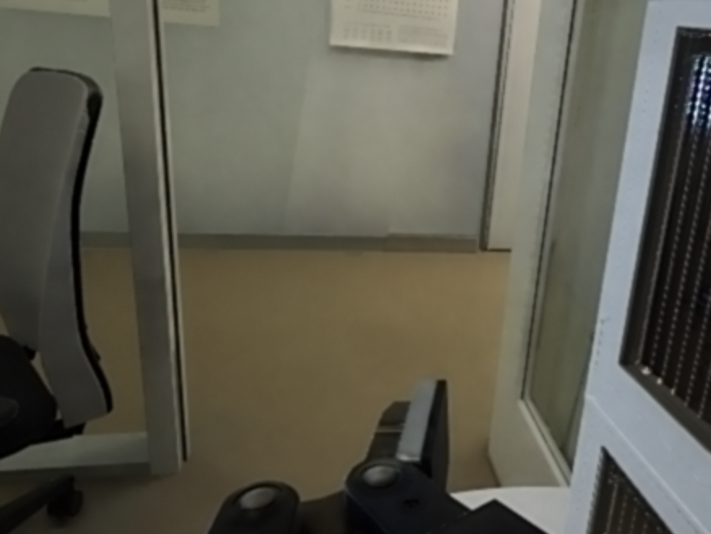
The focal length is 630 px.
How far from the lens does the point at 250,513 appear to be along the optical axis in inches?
4.01

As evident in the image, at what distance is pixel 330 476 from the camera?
183.6cm

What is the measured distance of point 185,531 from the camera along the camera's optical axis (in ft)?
5.508

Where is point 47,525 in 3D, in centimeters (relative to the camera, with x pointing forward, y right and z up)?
(172.3, -68.7, -60.7)

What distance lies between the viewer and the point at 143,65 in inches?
57.68

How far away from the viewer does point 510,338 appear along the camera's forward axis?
1.664m

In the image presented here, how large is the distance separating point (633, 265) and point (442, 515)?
1.002 feet

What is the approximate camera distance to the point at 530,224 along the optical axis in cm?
149.9

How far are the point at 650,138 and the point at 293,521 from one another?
31.2cm

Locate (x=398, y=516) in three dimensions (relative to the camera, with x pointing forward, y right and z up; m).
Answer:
(0.097, 0.008, -0.037)

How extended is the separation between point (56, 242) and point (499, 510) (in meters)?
1.174

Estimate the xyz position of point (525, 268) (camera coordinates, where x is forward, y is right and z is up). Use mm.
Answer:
(1539, 444, -3)

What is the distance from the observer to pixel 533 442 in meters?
1.488

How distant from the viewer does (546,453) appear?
142.9 centimetres

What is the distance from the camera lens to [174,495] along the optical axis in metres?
1.794
